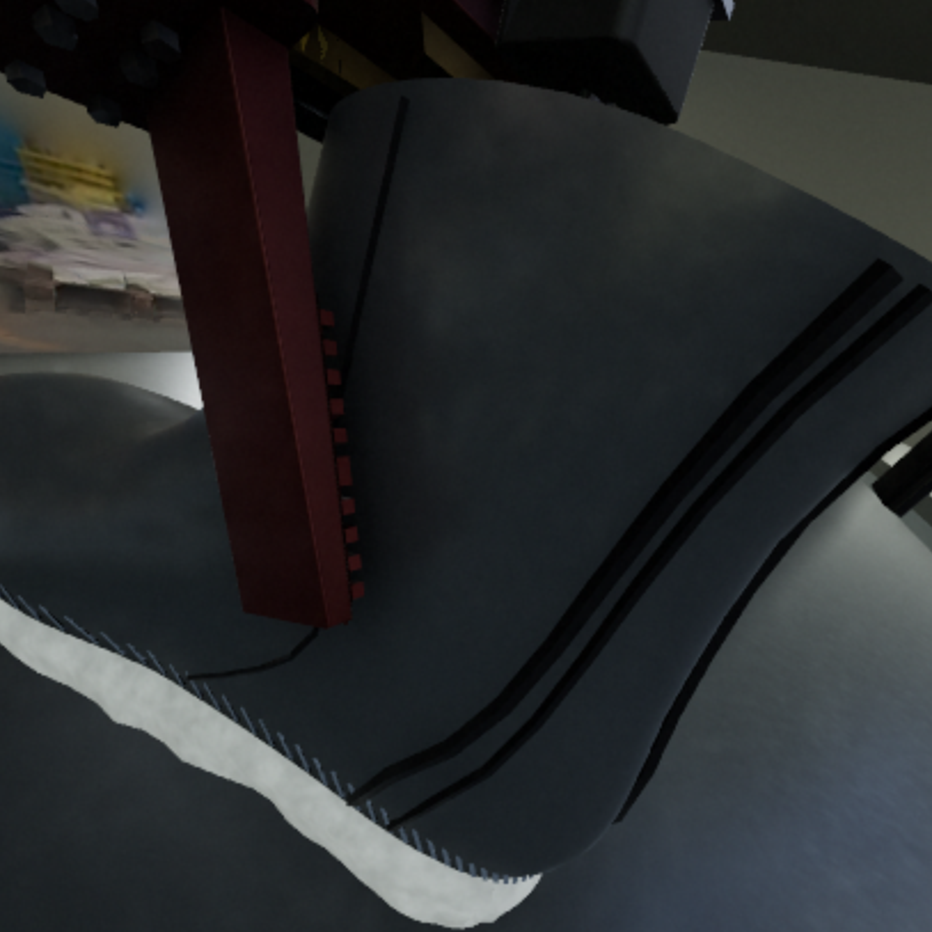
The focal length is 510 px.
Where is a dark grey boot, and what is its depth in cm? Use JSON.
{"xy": [511, 271], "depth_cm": 5.8}
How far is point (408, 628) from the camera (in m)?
0.082
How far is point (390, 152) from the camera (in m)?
0.062
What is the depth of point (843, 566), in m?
0.575
